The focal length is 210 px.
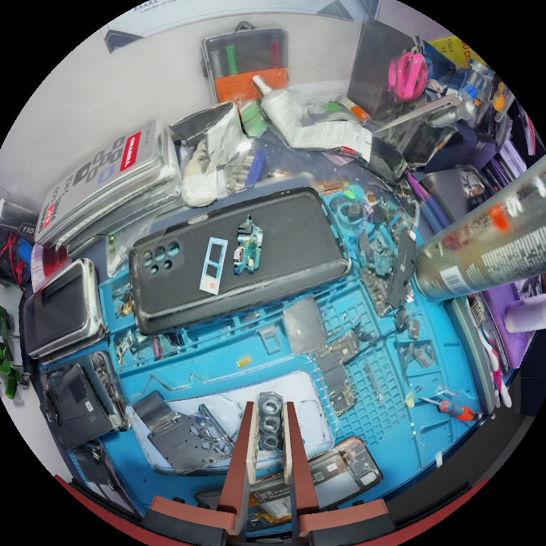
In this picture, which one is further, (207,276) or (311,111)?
(311,111)

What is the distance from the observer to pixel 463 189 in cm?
14.9

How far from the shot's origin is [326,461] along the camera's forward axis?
10.8 centimetres

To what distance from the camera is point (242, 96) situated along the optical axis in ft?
0.571

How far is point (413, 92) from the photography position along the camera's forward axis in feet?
0.365

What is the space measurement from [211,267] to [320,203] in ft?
0.324

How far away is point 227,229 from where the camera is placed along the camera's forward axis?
0.517 feet

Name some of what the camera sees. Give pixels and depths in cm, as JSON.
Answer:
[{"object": "small green circuit board", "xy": [246, 249], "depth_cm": 15.0}, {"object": "black phone case", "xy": [299, 247], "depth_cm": 15.2}, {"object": "screen box", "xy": [79, 200], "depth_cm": 12.7}]

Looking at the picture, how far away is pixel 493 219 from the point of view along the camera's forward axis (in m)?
0.064

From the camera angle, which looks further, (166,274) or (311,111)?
(311,111)

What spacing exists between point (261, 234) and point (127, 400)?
0.191 meters

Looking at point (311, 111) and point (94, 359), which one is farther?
point (311, 111)

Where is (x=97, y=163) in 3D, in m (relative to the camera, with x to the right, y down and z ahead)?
(-0.188, -0.117, 0.142)

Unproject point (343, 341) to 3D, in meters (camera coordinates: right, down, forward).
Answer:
(0.051, 0.050, 0.140)

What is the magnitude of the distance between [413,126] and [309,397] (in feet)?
0.880

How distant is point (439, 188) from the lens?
148 mm

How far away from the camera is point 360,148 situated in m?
0.183

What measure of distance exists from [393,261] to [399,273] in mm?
12
